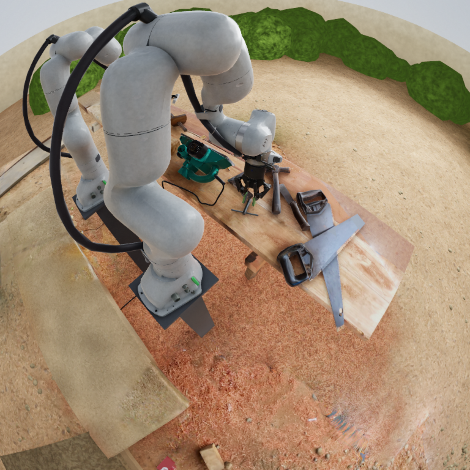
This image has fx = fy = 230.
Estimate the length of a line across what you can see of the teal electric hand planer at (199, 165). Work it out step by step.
True span ≈ 15.7 cm
Edges: (193, 180), (209, 146)
Span in the image = √((209 - 193)² + (180 - 146)²) = 38 px
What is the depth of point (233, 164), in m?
0.92
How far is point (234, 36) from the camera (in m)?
0.23
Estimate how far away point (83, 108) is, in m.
1.48
